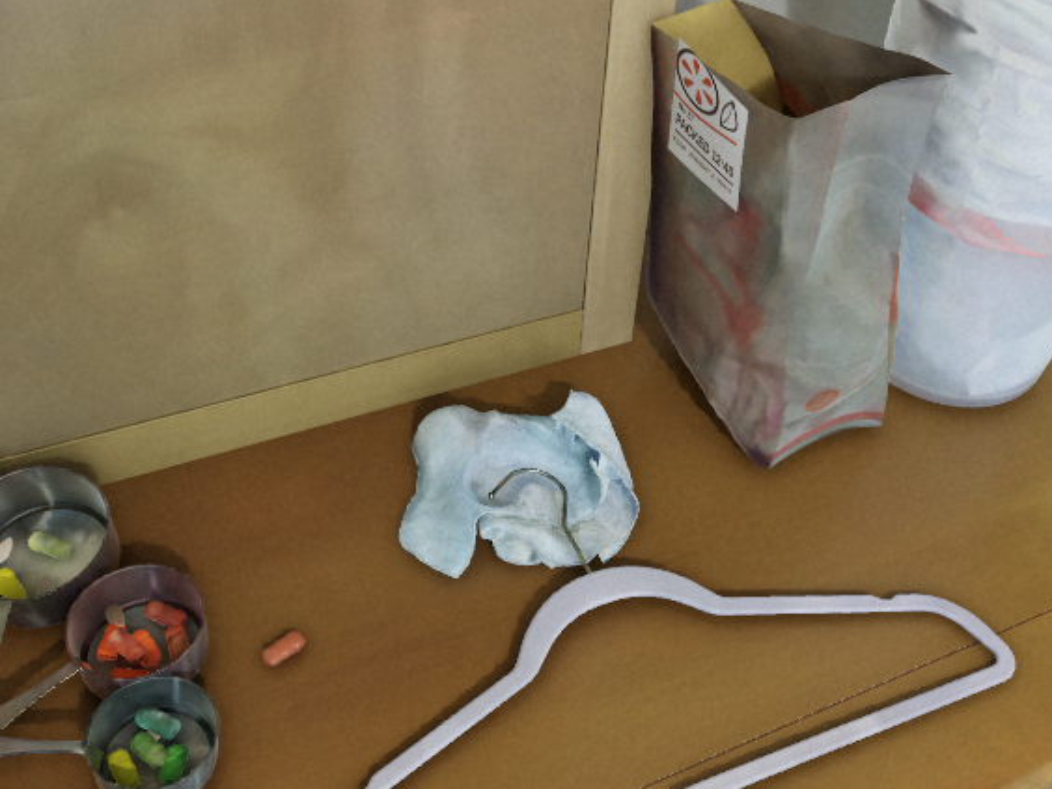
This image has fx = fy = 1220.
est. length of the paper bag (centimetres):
25.9
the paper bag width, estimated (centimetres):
16.8
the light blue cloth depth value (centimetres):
76.5
